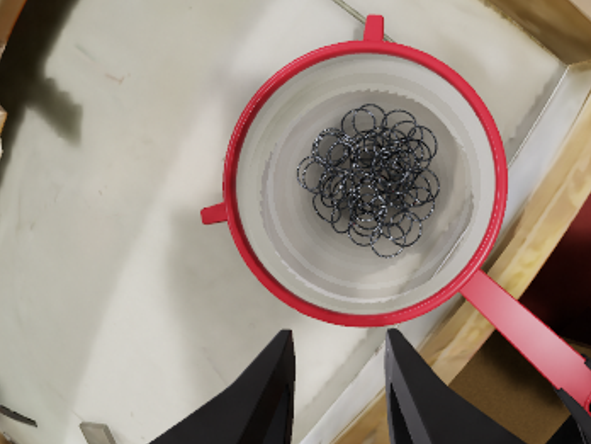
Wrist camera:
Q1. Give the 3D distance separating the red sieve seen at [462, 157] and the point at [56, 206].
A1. 27.5 centimetres.

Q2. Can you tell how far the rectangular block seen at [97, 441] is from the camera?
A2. 30.9 centimetres.

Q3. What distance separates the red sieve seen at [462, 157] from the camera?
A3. 19.3 centimetres.

